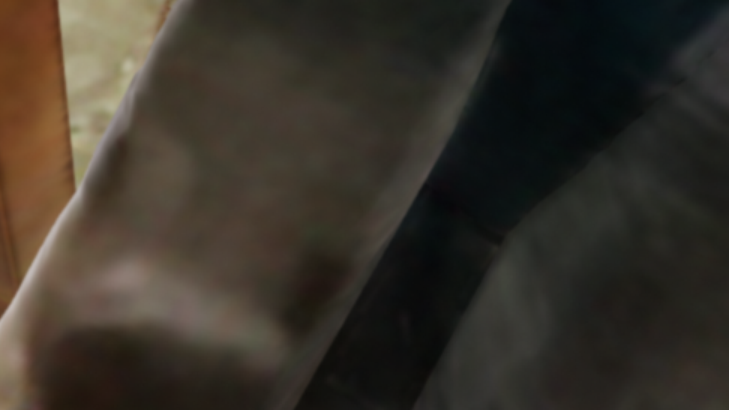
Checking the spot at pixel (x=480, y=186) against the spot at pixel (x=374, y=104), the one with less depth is the spot at pixel (x=374, y=104).
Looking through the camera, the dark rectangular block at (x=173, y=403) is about 9.2 inches away.
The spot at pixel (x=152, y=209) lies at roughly 9.1 inches from the camera.
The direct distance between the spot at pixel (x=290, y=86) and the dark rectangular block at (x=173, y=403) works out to 2.8 inches.
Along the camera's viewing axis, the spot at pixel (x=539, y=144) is 12.9 inches out.
